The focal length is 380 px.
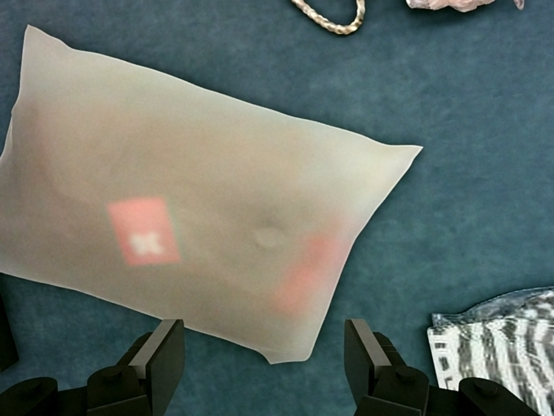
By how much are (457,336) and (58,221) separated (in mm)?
370

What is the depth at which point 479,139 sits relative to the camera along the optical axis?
0.353 m

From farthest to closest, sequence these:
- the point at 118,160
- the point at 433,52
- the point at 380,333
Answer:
1. the point at 433,52
2. the point at 118,160
3. the point at 380,333

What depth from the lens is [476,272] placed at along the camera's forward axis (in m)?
0.367

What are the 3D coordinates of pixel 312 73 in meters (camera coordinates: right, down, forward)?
(0.034, -0.125, 0.354)

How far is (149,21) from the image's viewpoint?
1.168ft

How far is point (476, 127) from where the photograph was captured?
35.2cm

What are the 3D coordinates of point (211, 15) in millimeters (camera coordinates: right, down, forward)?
(-61, -178, 353)

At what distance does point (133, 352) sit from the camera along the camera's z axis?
0.409ft

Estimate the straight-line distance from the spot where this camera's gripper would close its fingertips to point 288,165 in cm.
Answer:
19.7

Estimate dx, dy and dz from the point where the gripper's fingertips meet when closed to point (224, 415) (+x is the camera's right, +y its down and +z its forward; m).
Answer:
(-0.049, 0.163, 0.248)

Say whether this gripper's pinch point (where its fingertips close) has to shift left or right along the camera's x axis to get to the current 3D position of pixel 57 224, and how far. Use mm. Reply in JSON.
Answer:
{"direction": "left", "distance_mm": 186}

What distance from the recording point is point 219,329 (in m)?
0.343

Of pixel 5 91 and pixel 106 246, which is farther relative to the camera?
pixel 5 91

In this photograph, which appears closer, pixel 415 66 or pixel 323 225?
pixel 323 225

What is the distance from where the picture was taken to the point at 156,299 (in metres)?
0.339

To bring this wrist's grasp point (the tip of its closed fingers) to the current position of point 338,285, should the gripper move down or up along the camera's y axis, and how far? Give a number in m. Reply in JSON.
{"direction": "down", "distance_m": 0.024}

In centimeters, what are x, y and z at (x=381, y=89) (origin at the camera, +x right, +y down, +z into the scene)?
(9.7, -11.0, 35.3)

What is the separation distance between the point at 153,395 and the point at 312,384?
1.017ft

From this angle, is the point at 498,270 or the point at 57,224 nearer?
the point at 57,224

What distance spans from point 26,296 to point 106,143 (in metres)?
0.197

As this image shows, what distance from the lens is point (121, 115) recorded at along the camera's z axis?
321 millimetres

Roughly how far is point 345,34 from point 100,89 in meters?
0.223

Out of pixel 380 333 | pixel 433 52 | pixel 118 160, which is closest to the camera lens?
pixel 380 333

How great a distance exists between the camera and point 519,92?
34.7 cm

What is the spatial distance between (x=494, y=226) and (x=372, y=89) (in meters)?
0.174

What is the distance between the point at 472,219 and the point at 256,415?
0.958 ft
